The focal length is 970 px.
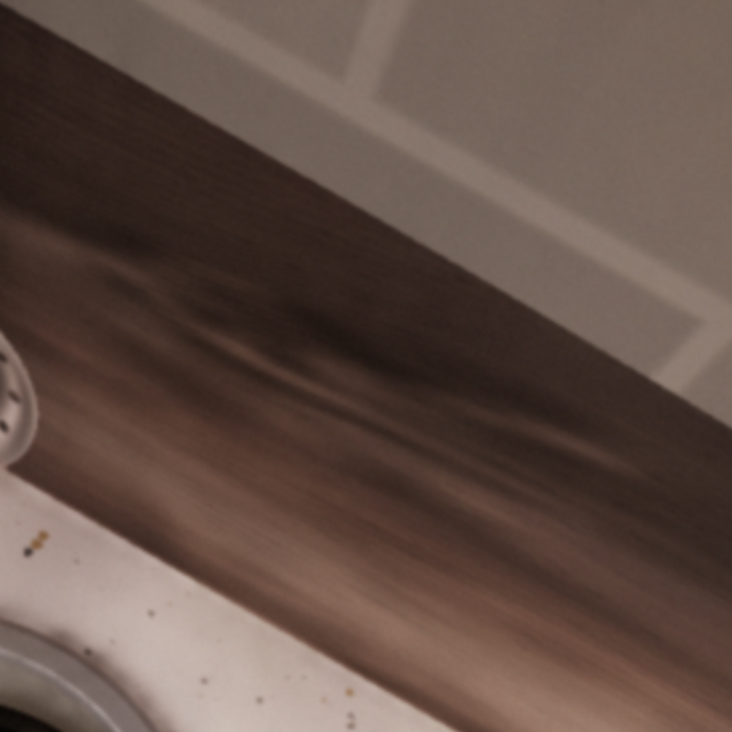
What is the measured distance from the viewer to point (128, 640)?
0.231 m

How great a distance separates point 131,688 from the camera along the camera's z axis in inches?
8.79

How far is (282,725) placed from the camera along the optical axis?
0.230 metres

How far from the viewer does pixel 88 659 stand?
0.224m

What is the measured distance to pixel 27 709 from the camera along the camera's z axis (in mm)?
206

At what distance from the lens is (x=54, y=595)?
9.12 inches
